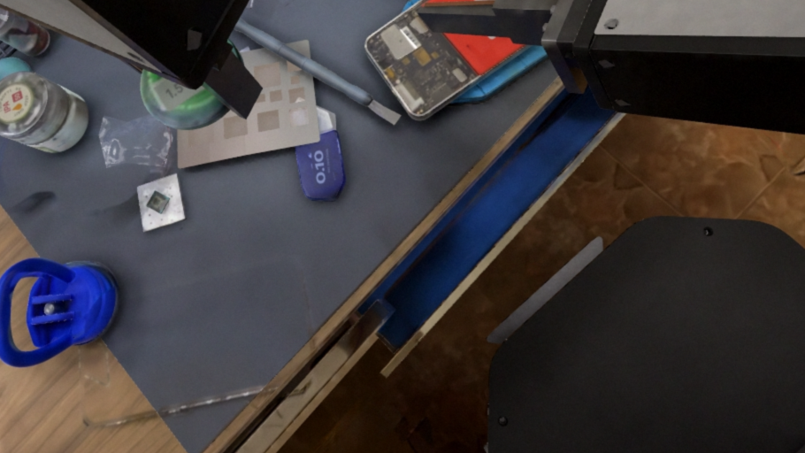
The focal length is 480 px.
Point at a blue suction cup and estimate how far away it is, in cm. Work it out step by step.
Location: (54, 303)
Opposite edges: (55, 261), (55, 356)
Size in the image = 356 - 261 = 95 px
Real size ≈ 5.7 cm
Distance = focal length * real size / size in the image = 480 * 5.7 / 95 = 28.8 cm
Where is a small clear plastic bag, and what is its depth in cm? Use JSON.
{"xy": [148, 142], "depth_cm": 33.1}
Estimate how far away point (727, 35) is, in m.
0.137
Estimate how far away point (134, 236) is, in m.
0.337
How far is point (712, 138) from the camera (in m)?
0.993
